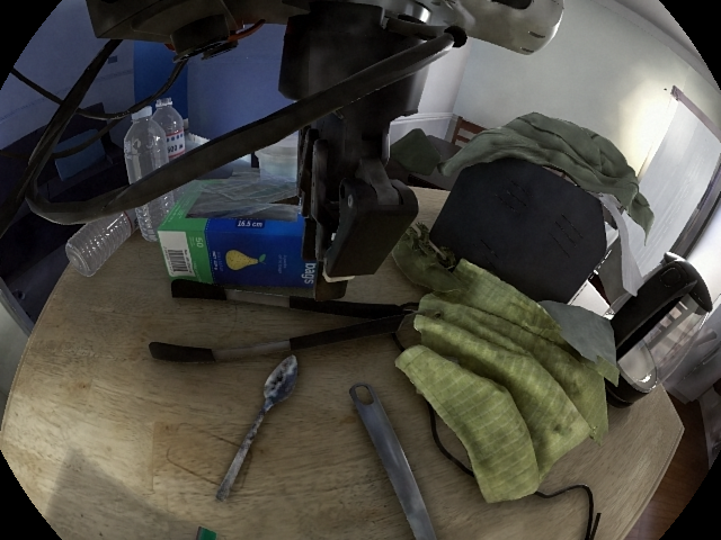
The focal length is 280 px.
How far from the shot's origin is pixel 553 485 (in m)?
0.176

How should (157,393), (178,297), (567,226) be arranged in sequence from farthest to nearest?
(178,297) > (567,226) > (157,393)

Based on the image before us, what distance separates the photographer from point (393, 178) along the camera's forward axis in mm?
1066

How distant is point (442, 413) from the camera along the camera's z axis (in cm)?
22.3

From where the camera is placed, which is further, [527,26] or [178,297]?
[178,297]

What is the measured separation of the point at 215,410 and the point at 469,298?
310 millimetres

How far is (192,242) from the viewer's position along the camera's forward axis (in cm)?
26.6

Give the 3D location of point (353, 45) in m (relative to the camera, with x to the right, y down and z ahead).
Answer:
(-0.003, -0.087, 0.083)

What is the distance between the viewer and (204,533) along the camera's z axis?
115 millimetres

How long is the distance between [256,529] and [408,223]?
236mm

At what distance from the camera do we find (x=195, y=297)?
28.3 cm

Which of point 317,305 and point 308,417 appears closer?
point 308,417

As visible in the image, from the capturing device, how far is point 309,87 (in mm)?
97

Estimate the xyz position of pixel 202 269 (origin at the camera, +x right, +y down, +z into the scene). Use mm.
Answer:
(-187, -1, 291)

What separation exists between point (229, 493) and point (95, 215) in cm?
22.2

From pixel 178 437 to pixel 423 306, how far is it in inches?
11.76

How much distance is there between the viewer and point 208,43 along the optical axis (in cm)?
6.1
